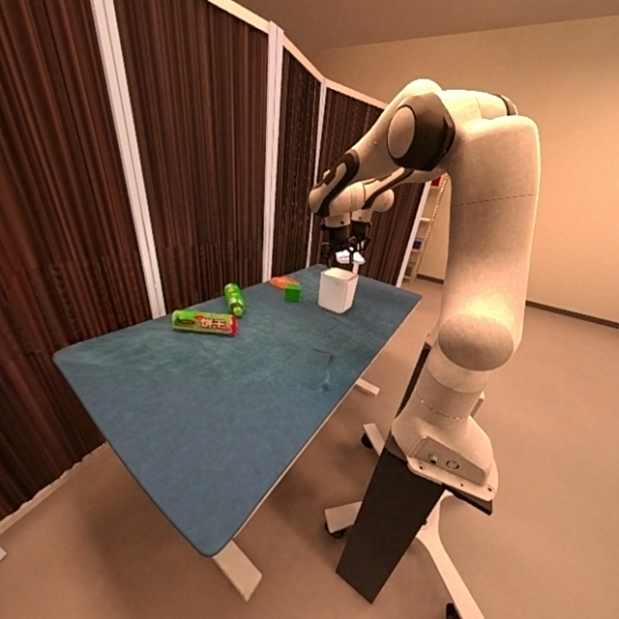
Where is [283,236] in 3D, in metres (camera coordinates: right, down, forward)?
(-0.159, -0.454, 1.549)

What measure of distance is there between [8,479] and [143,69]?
4.646 ft

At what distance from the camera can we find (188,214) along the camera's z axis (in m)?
1.084

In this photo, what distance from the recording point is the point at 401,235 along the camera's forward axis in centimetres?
228.8

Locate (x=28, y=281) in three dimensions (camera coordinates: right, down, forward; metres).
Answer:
(-0.824, -0.081, 0.730)

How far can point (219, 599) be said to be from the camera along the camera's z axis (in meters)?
0.815

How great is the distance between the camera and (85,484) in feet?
3.470

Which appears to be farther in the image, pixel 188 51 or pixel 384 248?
pixel 384 248

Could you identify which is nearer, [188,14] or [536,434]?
[188,14]

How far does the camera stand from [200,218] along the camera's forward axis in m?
1.121

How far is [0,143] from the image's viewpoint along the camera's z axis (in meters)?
0.614

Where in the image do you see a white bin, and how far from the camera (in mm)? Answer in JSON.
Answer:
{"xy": [337, 298], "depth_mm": 1107}

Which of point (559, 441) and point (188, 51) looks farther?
point (559, 441)

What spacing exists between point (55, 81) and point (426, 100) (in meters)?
0.964

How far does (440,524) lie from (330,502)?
478 millimetres

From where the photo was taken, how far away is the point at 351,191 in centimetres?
75.0

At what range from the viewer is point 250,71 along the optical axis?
1026 millimetres

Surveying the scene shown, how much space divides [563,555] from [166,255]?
6.829 ft
